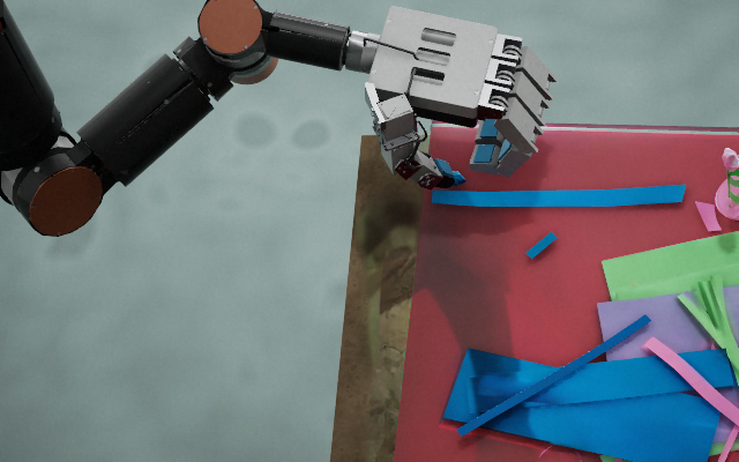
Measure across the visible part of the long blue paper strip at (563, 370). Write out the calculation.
Actual size ≈ 22.4 cm
Edges: (459, 434), (648, 318)
Size in pixels = √((648 - 459)² + (434 - 318)²) = 222 px
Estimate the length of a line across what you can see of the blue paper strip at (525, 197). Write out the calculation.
Actual size ≈ 25.9 cm
Edges: (432, 200), (683, 194)
Size in pixels = √((683 - 432)² + (200 - 194)²) = 251 px
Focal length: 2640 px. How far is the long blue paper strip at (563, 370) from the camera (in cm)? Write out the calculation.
Depth = focal length × actual size / size in pixels = 2640 × 22.4 / 222 = 266.4 cm
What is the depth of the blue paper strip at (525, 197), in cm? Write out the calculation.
Depth = focal length × actual size / size in pixels = 2640 × 25.9 / 251 = 272.4 cm
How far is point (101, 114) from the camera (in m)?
2.704
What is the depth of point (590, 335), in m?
2.635
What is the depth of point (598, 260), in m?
2.683
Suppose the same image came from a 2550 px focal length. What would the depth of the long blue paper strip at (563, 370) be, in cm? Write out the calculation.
Depth = focal length × actual size / size in pixels = 2550 × 22.4 / 222 = 257.3 cm
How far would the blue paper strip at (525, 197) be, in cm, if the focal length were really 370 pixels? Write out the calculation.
Depth = focal length × actual size / size in pixels = 370 × 25.9 / 251 = 38.2 cm
